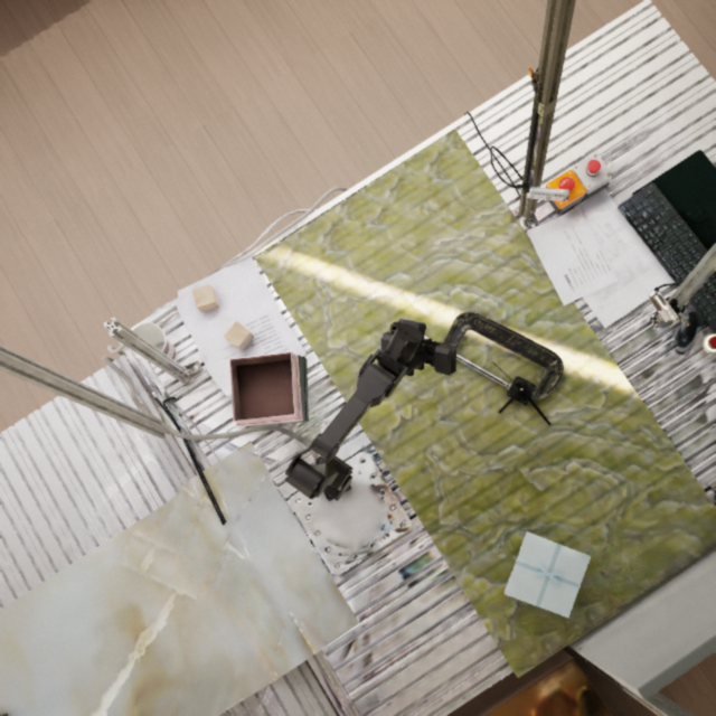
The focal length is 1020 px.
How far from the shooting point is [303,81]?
351.8 centimetres

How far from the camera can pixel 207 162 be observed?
349.1 cm

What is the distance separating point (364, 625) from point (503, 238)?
1005 mm

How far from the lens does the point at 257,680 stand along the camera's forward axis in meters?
2.489

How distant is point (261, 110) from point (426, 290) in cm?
127.6

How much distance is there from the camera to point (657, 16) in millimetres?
2646

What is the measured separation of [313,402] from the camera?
252.7cm

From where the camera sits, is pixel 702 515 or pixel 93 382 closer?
pixel 702 515

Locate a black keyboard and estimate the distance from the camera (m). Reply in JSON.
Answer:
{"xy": [659, 229], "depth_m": 2.517}

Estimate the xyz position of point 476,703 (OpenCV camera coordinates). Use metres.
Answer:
(0.309, 0.903, 2.679)

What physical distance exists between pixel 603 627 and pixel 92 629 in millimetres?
1244

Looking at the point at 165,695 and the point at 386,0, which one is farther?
the point at 386,0

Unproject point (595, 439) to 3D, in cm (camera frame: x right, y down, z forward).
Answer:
(56.8, 19.4, 244.5)

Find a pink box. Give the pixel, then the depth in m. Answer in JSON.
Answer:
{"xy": [274, 374], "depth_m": 2.401}

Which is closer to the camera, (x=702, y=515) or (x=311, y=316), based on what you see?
(x=702, y=515)

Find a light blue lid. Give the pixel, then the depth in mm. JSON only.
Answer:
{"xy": [547, 566], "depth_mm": 2324}

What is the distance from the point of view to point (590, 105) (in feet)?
8.577

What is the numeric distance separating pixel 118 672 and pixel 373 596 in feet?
2.196

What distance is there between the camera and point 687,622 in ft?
5.872

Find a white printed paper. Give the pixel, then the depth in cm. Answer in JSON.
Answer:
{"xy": [577, 267], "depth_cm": 252.9}

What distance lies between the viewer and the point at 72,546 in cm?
259.8
